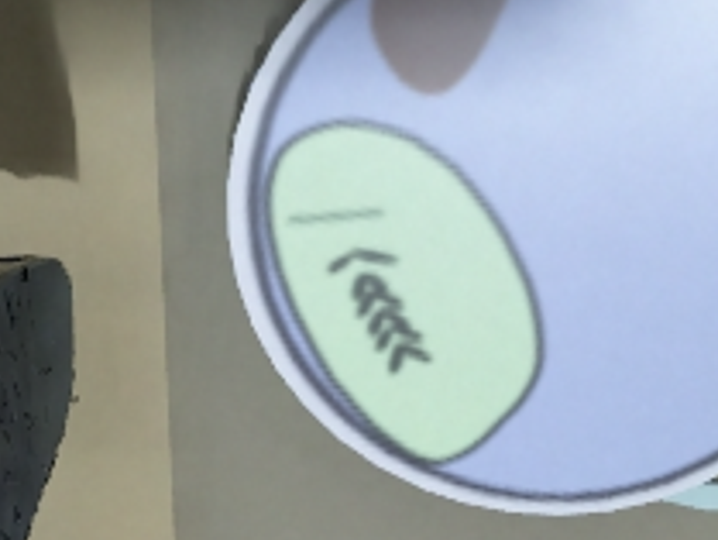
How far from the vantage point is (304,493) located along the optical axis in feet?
0.74

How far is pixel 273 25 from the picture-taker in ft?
0.64

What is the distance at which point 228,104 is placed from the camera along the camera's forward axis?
20.0 cm

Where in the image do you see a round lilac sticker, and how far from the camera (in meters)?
[575,318], 0.206 meters

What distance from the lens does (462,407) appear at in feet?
0.69

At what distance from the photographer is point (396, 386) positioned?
210 mm

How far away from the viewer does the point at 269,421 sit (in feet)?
0.72

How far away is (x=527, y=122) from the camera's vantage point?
196mm

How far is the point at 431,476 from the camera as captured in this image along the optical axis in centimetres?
21.5
